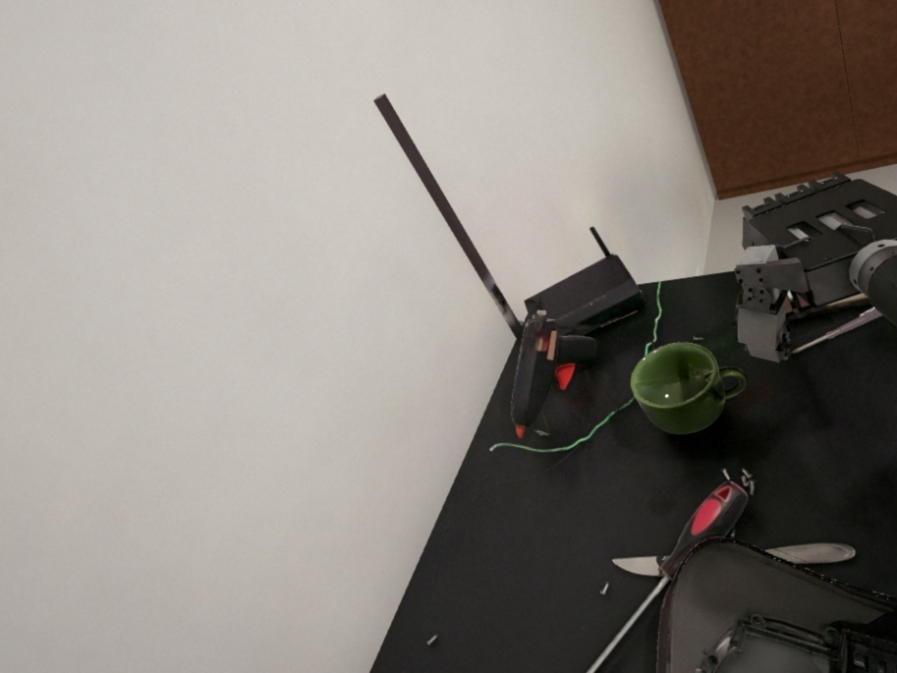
How far is the screwdriver located at [719, 522] from where the picture was taken in cm? 54.6
What's the camera's distance to the black glue gun located at [537, 360] in cm? 73.5
what's the real distance the screwdriver located at [719, 522] to the table knife located at [836, 550]
Report lengths in cm. 9.4
In terms of depth, which comes first from the camera: the green mug located at [662, 382] or the table knife located at [836, 550]? table knife
Ignore everything else; how wide is the green mug located at [662, 382] in cm? 10.3
